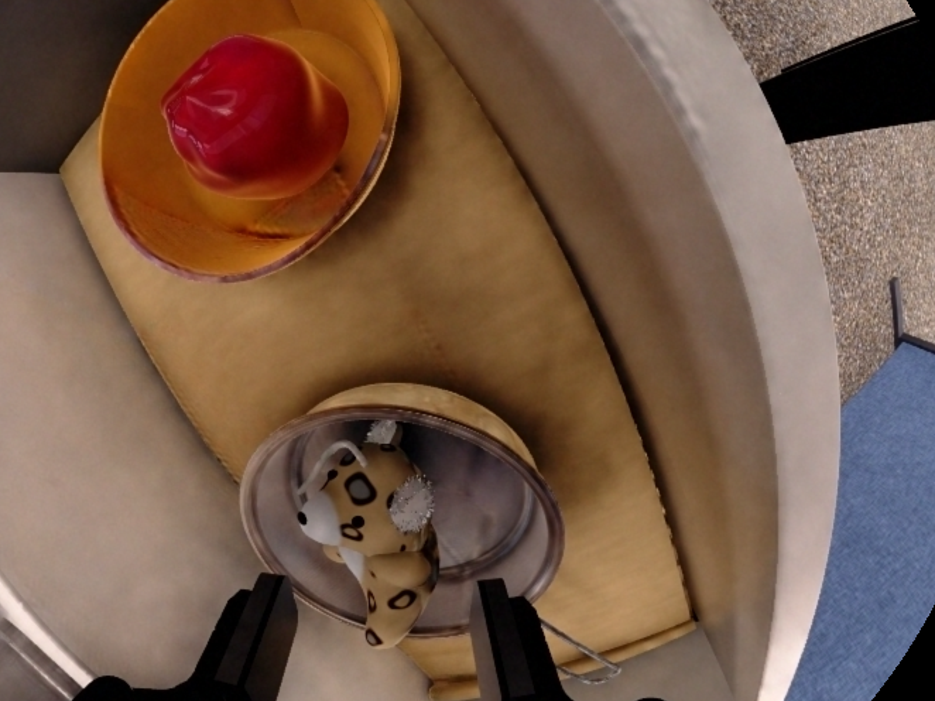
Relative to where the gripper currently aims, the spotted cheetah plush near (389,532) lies 0cm right and 2cm up.
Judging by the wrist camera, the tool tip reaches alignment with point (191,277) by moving up.
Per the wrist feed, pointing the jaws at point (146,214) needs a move up.
